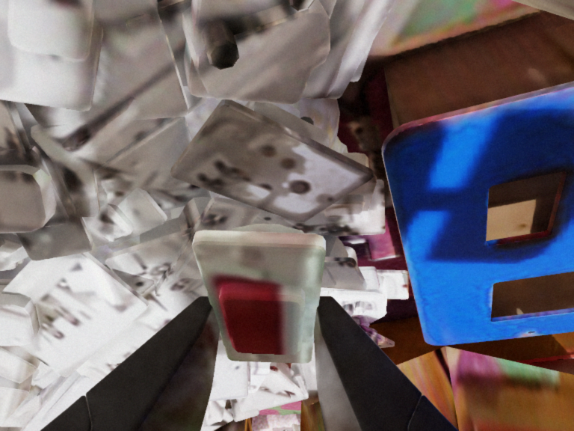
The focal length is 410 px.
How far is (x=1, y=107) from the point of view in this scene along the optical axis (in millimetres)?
107

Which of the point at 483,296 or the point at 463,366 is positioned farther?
the point at 463,366

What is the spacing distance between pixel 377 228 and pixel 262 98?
10.0cm

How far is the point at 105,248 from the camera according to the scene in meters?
0.17

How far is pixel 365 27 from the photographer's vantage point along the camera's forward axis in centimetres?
11.6

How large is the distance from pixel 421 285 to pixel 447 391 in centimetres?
7.5

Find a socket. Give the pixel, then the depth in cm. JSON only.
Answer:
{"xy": [274, 156], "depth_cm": 12.7}

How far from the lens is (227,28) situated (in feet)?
0.29

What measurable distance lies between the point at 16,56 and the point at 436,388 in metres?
0.22

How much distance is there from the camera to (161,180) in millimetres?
151

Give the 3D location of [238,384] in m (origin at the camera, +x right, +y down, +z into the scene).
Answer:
(-0.026, 0.088, 0.211)

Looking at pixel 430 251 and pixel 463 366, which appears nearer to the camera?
pixel 430 251

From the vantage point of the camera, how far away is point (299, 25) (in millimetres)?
92

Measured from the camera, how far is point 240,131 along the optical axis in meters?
0.12

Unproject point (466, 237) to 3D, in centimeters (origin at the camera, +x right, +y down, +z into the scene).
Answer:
(6.0, 0.7, 13.6)

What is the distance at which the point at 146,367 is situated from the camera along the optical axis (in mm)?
64

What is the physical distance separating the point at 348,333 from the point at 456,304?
11.9 centimetres
